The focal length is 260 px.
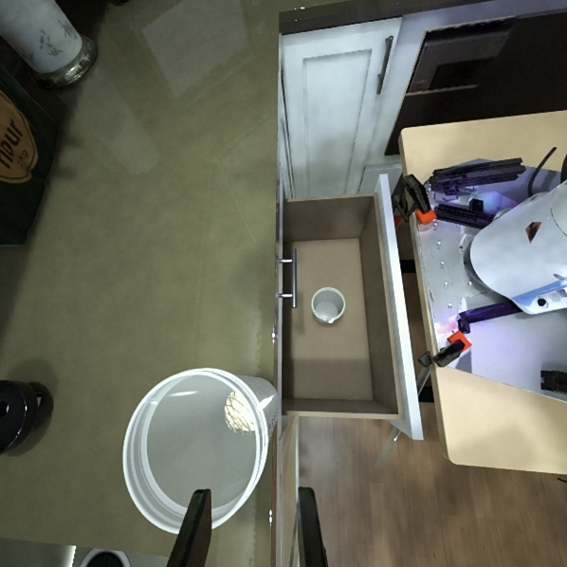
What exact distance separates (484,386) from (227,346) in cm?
42.9

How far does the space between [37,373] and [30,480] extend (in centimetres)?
14.0

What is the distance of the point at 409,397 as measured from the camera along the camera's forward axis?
503 millimetres

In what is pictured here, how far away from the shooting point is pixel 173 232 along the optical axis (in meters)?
0.43

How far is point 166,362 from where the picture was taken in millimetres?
365

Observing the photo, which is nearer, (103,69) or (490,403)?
(490,403)

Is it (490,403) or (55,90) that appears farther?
(55,90)

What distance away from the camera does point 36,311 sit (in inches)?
16.30

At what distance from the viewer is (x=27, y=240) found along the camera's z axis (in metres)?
0.46

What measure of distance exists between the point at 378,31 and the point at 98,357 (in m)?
0.90

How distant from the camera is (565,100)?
0.80 meters

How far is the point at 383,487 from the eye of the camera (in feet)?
3.41

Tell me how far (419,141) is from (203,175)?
1.603 feet

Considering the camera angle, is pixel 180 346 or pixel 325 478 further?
pixel 325 478

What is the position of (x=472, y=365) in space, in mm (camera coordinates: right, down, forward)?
(313, 137, 439)

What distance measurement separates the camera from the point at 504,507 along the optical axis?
985mm

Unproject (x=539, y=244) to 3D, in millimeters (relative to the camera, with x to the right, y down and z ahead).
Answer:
(331, -50, 348)
